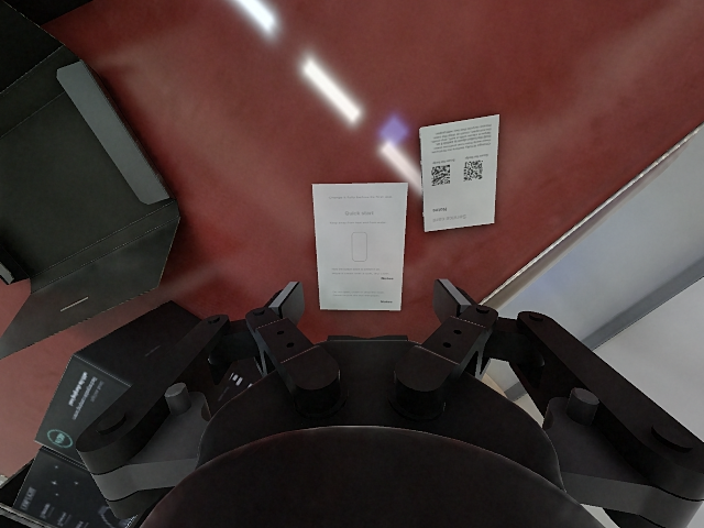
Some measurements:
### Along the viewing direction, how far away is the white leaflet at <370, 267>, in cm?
18.5 centimetres

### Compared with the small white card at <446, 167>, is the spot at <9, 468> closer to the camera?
no

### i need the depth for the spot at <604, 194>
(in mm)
161 millimetres

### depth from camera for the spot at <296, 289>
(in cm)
13.7 centimetres

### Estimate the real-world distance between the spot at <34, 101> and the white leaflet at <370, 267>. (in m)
0.267 metres

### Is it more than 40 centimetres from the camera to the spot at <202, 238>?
no

